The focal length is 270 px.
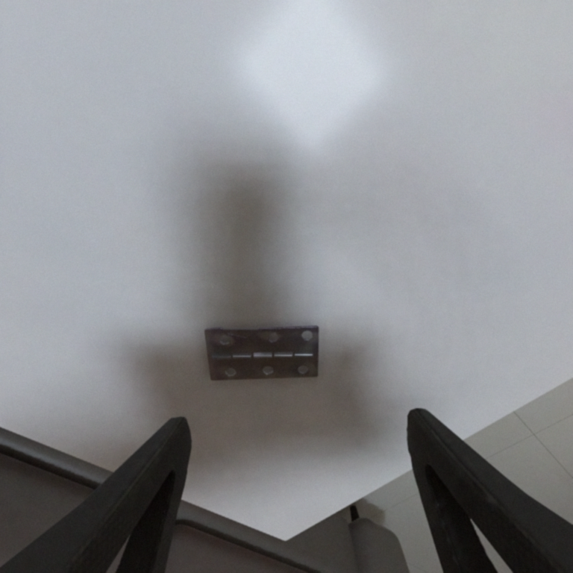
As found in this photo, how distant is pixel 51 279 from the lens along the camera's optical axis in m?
0.116

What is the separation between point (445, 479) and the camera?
0.230ft

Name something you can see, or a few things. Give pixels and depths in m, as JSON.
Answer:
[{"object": "hinge", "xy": [245, 342], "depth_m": 0.133}]

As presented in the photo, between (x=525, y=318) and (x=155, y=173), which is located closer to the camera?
(x=155, y=173)

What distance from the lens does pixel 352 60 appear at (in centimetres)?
8.8

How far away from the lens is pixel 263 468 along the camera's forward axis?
182mm

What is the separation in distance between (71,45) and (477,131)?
137mm

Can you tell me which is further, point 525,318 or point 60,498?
point 60,498

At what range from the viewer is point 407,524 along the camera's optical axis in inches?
44.07

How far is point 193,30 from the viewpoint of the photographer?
0.273 ft

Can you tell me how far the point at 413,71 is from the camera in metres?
0.090

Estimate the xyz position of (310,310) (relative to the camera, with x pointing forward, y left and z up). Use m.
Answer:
(0.129, -0.011, -0.011)

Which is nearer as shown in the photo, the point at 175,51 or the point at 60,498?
the point at 175,51

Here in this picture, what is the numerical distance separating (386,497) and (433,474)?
4.047 feet

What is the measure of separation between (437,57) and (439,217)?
2.11 inches

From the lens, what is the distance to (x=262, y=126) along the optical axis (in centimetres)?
9.5

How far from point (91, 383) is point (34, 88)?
0.420 feet

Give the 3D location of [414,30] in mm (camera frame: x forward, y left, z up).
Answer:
(86, -40, 80)
